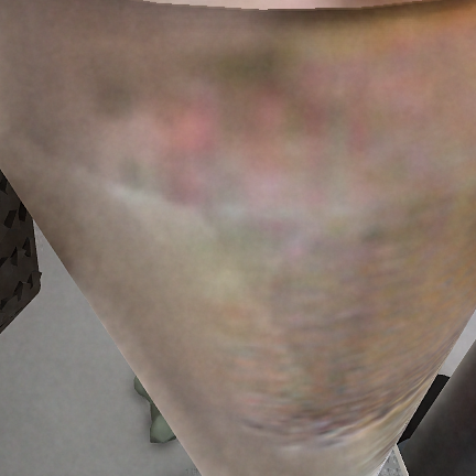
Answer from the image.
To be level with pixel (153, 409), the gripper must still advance 0.176m.
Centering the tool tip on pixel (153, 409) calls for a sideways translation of 0.085m left.
